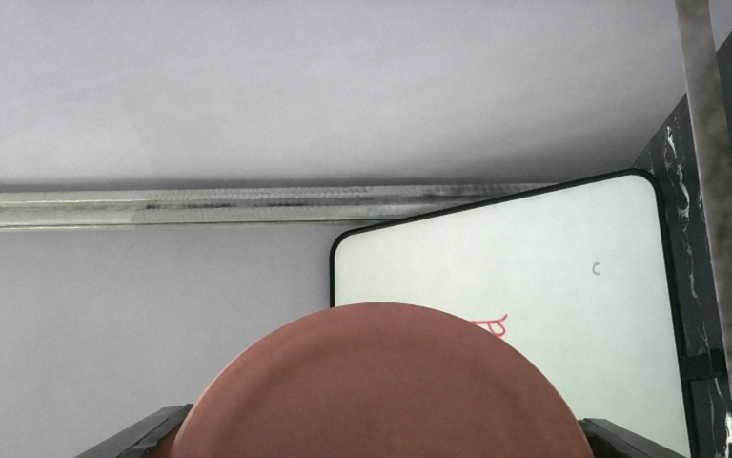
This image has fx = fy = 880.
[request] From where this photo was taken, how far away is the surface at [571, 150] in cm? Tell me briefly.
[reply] The distance from the camera to the surface at [571, 150] is 77.1 cm.
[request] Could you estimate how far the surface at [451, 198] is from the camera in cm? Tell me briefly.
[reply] Seen from the camera, the surface at [451, 198] lies at a depth of 80.7 cm.
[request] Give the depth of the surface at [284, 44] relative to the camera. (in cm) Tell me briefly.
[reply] Measured from the camera, the surface at [284, 44] is 60.1 cm away.
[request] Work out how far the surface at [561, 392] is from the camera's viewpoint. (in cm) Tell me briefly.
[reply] The surface at [561, 392] has a depth from the camera of 66.1 cm.
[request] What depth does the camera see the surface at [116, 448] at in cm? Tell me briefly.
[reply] From the viewpoint of this photo, the surface at [116, 448] is 10.7 cm away.
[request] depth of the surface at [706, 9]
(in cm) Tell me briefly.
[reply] Seen from the camera, the surface at [706, 9] lies at a depth of 36.3 cm.
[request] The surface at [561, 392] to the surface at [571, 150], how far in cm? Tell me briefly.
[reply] Measured point to point, the surface at [561, 392] and the surface at [571, 150] are 22.3 cm apart.
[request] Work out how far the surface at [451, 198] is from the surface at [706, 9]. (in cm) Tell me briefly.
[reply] The distance from the surface at [451, 198] to the surface at [706, 9] is 45.3 cm.
